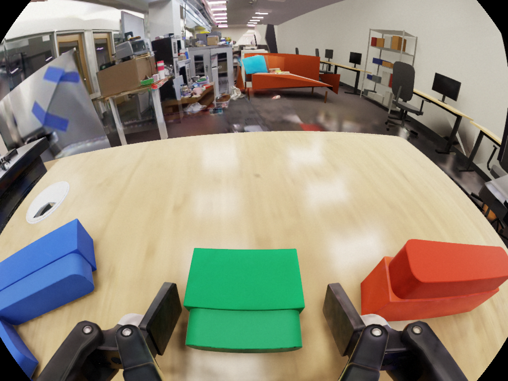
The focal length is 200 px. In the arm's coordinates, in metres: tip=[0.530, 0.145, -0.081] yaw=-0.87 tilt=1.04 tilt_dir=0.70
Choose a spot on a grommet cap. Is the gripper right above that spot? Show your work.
Grommet cap: pixel (55, 194)
Spot straight below the gripper: (252, 296)
Error right in the image ≈ -0.294 m
Error up in the image ≈ 0.099 m
Image right, in the arm's axes = (cos(yaw), sin(yaw)) = (cos(-0.87), sin(-0.87)) = (0.645, -0.764)
Image up, in the arm's axes = (-sin(yaw), cos(yaw)) = (0.764, 0.645)
Move = error right × image right + error up × image up = -0.294 × (0.645, -0.764) + 0.099 × (0.764, 0.645) = (-0.114, 0.288) m
Goal = tip + move = (0.530, 0.145) + (-0.114, 0.288) = (0.416, 0.433) m
Distance to move = √((-0.114)² + 0.288²) = 0.310 m
Lined up (within 0.02 m)? 0.310 ≥ 0.02, so no
